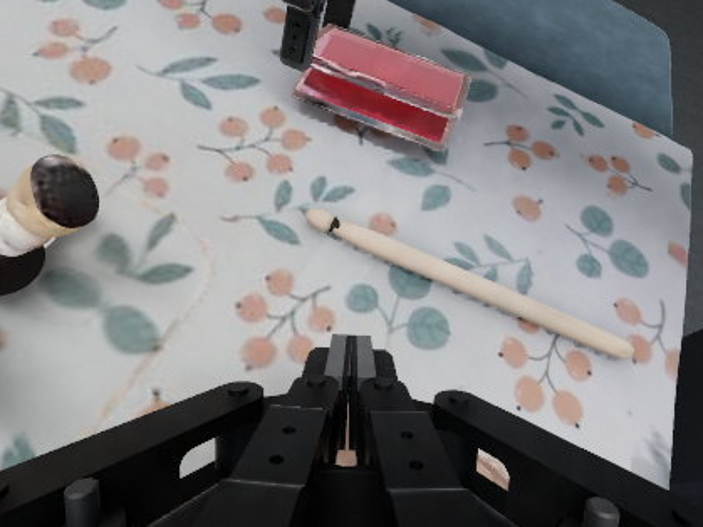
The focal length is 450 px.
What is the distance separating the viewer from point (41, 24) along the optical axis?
362 millimetres

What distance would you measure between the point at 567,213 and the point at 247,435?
1.153ft

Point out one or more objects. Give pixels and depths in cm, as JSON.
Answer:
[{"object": "red flat case", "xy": [336, 79], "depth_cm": 36.0}, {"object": "wooden stick", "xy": [532, 313], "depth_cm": 30.4}]

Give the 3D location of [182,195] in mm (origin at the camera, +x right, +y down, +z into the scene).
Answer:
(-115, -46, 310)

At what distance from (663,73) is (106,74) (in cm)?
58.7

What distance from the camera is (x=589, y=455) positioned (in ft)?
0.290

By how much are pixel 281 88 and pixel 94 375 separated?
26.0cm

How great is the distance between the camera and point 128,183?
0.307 meters

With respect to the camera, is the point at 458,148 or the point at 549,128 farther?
the point at 549,128

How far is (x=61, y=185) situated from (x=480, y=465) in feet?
0.733

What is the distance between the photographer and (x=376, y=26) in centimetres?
45.3

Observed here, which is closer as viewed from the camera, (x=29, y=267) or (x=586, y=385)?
(x=29, y=267)

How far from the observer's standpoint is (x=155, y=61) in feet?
1.204

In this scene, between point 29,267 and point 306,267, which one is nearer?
point 29,267

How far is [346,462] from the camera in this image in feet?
0.660

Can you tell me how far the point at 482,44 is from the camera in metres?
0.477

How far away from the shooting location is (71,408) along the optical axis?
0.769 ft

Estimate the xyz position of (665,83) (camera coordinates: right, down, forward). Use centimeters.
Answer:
(36.3, -20.8, 51.6)
